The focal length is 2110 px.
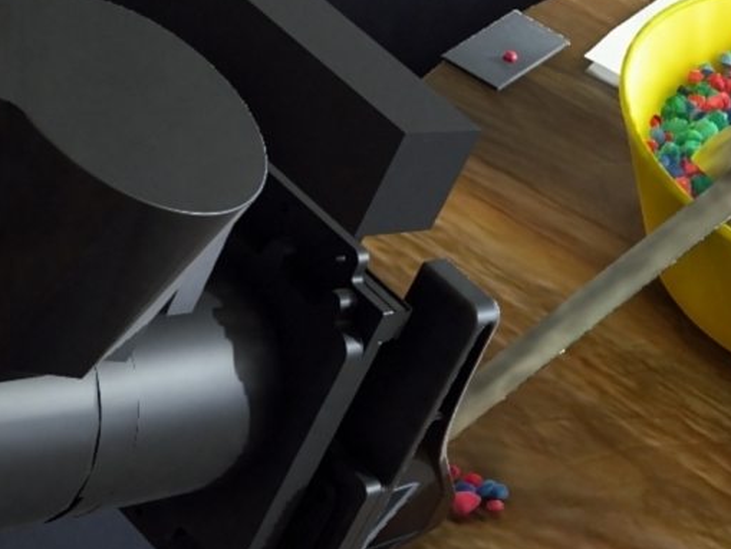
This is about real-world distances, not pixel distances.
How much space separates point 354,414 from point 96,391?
0.266ft

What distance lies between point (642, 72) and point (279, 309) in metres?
0.26

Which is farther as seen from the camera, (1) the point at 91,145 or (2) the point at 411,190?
(2) the point at 411,190

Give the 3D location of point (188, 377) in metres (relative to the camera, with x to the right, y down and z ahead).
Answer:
(-0.038, 0.022, 0.459)

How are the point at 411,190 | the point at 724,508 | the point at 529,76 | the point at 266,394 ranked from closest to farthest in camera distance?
the point at 411,190, the point at 266,394, the point at 724,508, the point at 529,76

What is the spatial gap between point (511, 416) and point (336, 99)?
0.25 meters

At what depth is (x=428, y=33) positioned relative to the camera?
77.38 inches

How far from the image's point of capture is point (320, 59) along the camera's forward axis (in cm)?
42.6

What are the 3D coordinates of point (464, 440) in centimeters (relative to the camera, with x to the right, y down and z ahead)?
(3.0, 5.0, 63.8)

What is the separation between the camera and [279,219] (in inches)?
19.13

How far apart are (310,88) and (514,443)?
238mm

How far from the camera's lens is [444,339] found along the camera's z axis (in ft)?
1.58

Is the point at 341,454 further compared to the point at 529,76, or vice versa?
the point at 529,76

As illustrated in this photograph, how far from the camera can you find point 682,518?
630mm

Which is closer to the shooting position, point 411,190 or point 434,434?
point 411,190

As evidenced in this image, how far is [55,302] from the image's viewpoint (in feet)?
1.26

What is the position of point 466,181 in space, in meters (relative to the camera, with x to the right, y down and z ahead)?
(0.035, -0.032, 0.737)

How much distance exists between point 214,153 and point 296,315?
9.1 centimetres

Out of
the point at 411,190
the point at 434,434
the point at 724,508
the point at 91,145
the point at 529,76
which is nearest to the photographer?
the point at 91,145

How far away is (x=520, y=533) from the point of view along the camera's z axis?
24.13 inches

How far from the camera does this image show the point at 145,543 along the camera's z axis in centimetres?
151.6

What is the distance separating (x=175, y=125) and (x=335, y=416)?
0.11 meters

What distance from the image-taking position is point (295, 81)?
0.43m
